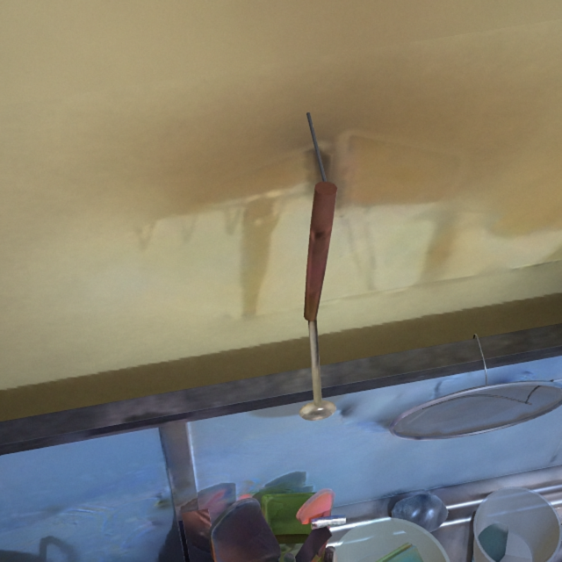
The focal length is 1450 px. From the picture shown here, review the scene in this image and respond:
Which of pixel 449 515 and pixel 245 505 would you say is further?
pixel 449 515

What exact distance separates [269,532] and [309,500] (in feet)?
0.212

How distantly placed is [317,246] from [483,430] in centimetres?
38.9

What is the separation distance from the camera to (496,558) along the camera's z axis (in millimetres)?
1576

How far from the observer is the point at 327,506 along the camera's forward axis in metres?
1.400

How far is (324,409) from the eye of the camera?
1.223m

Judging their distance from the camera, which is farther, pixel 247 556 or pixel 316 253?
pixel 247 556

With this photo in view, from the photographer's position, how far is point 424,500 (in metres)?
1.572

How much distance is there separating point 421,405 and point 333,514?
338 mm

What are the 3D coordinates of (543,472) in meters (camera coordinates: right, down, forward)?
(0.294, 0.215, 1.625)

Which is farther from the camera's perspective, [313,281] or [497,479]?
[497,479]

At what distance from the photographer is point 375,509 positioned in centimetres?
160.1

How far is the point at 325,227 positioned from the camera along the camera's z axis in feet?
3.515

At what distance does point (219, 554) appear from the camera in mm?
1375

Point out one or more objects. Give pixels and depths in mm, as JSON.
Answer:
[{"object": "hanging ladle", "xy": [316, 283], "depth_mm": 1111}, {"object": "hanging strainer", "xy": [501, 402], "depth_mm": 1373}]

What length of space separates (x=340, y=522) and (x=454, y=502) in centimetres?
26.6

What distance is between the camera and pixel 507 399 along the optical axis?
1.353m

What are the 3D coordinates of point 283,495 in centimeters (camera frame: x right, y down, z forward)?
(0.2, 22.1, 149.1)
